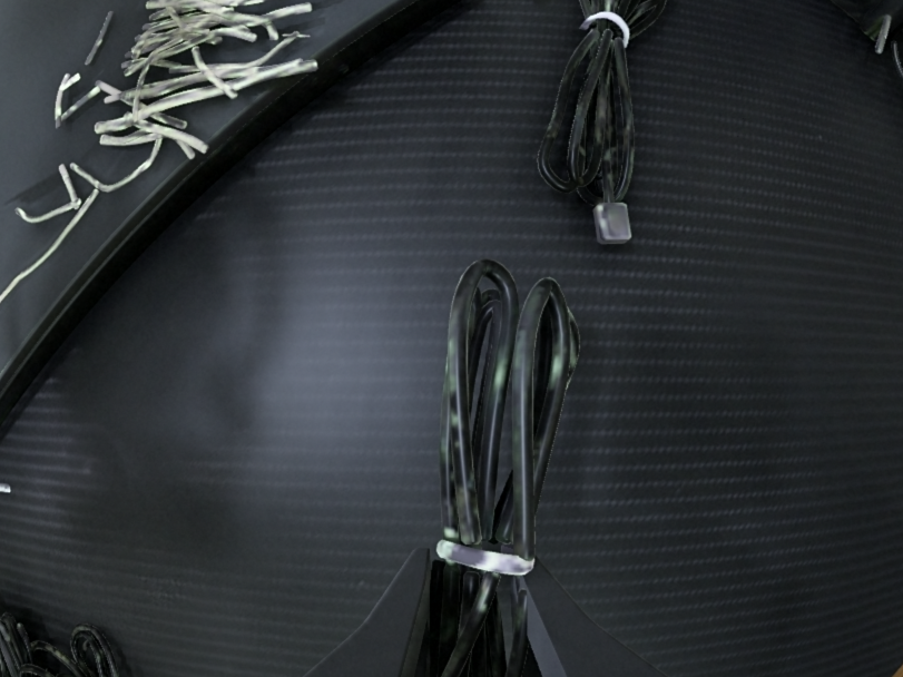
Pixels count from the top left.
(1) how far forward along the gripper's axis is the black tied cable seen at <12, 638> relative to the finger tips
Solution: 1.1cm.
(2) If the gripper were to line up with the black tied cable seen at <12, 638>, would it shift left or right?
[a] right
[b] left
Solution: b
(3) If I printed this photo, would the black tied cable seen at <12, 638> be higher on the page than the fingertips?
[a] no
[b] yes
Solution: a
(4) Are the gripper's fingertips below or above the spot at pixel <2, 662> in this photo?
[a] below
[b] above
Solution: b
